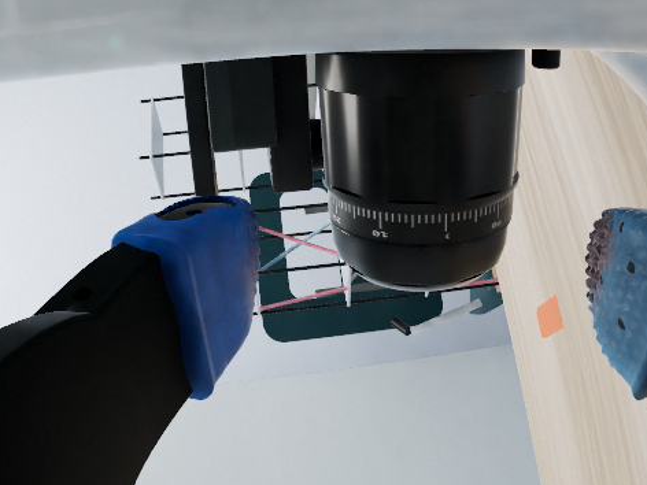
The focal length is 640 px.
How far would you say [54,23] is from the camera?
3.30 inches

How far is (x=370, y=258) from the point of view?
13.1cm

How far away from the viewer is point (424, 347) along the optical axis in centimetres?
172.4

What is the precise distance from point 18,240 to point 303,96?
1834mm

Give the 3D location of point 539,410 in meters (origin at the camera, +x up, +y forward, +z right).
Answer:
(-0.112, 0.395, 0.142)

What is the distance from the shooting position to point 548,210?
356mm

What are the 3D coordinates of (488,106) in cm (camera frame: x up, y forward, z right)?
(2.6, 11.6, 3.1)

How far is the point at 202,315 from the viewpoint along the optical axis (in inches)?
3.80

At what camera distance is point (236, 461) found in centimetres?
136.9

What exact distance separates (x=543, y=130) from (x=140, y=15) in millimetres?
310

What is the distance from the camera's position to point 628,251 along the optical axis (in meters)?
0.095

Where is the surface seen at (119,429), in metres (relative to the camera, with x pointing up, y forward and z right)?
(-0.026, 0.084, -0.029)

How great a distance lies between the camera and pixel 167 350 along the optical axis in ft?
0.310

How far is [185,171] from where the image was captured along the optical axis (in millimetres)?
1860
